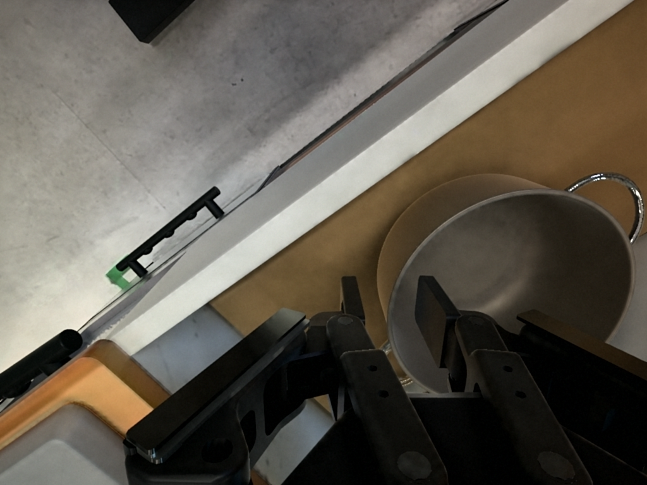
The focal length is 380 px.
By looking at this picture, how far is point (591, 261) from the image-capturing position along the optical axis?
0.200 metres

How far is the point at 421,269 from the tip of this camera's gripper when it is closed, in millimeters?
77

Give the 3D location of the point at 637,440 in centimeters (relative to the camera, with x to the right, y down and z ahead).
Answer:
(8.2, 5.2, 10.1)

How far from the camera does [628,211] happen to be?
233 mm

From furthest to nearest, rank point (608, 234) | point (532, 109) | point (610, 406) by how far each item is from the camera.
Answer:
point (532, 109), point (608, 234), point (610, 406)

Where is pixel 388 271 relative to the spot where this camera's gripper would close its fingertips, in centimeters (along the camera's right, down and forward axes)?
(0.5, -0.9, 1.8)

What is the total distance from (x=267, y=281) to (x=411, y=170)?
0.107 meters

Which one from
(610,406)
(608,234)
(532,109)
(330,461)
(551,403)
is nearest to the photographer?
(330,461)

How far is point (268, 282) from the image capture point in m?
0.235

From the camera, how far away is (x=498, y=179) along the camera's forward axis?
0.181 metres

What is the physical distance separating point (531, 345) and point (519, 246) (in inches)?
5.36

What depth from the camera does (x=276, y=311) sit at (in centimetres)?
24.4

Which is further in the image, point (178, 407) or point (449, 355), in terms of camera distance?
point (449, 355)

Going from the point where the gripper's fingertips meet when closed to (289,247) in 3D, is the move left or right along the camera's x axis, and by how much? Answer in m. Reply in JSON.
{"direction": "left", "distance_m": 0.047}

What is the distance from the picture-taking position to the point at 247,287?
0.773 ft

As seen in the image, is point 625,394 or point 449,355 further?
point 449,355

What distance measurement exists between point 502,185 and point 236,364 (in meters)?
0.138

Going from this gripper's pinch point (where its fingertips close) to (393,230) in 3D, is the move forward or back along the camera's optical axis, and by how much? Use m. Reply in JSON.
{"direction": "forward", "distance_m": 0.032}

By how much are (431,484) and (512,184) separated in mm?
142

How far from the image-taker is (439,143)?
211mm

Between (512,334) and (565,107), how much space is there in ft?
0.481

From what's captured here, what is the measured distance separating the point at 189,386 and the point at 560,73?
22.4 cm

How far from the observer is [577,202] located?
17.0cm

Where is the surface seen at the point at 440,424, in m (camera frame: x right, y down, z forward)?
(0.026, 0.040, 0.085)

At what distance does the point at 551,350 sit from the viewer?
0.362ft

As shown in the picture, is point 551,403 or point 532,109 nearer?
point 551,403

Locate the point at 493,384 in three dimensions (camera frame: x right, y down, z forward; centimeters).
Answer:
(3.9, 3.3, 8.8)
